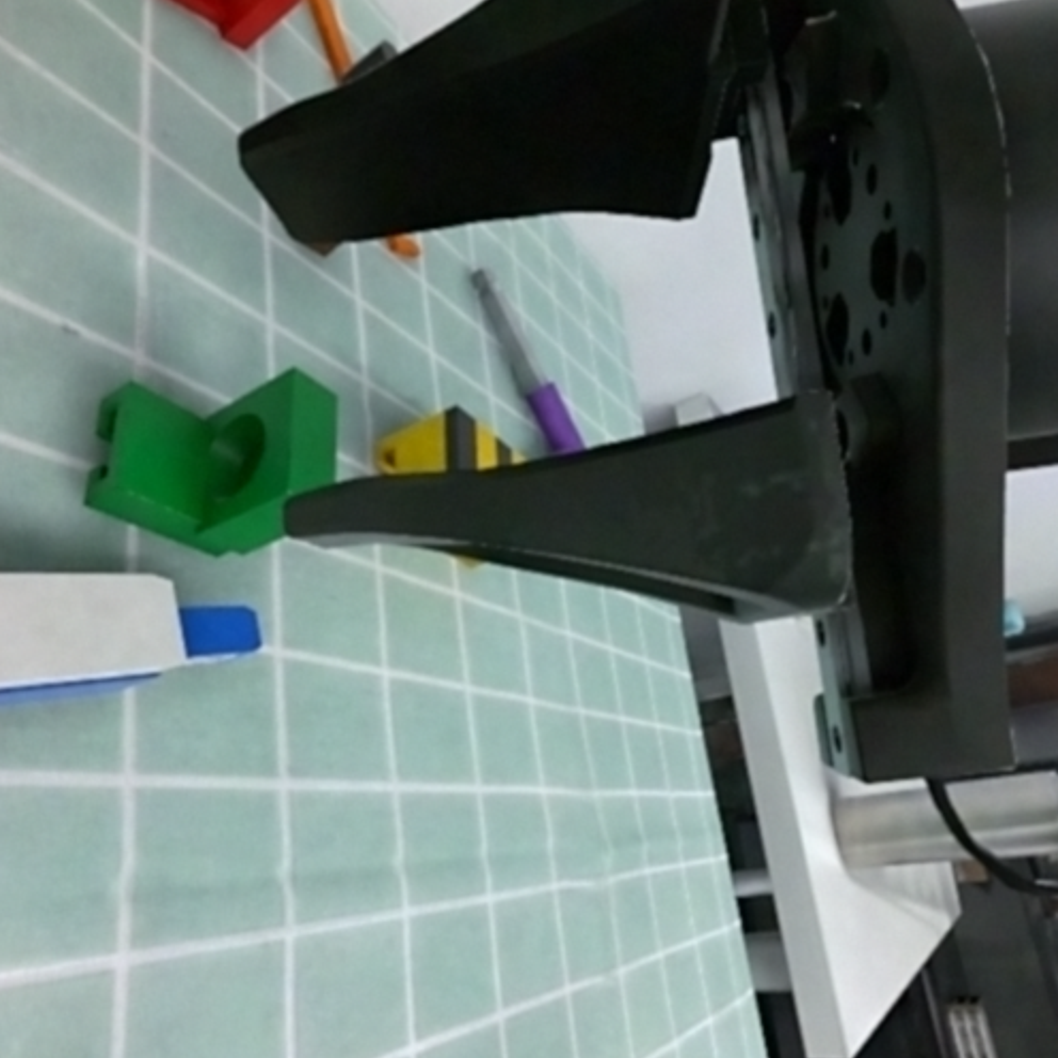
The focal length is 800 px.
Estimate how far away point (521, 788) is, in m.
0.331
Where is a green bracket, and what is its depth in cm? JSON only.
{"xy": [218, 504], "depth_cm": 20.9}
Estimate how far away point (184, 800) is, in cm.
20.1
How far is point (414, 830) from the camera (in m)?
0.269
